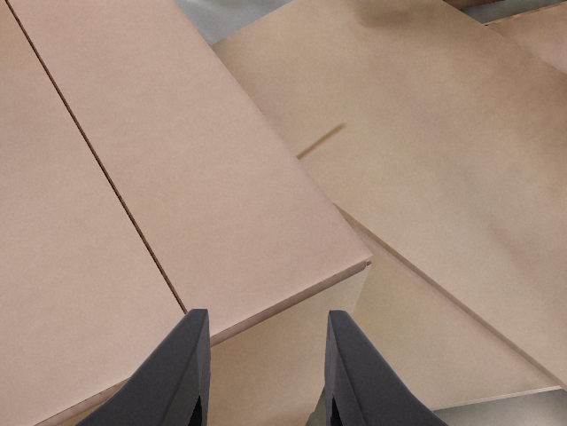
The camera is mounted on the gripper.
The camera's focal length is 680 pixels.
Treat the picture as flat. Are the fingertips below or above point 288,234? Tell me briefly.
In the picture, the fingertips are below point 288,234.
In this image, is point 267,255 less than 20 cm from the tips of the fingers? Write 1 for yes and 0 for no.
1
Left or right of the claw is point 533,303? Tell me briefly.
Right, that's it.
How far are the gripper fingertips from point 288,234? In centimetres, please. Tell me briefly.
roughly 11.0 cm
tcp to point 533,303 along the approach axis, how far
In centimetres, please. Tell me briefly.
23.3 cm more.
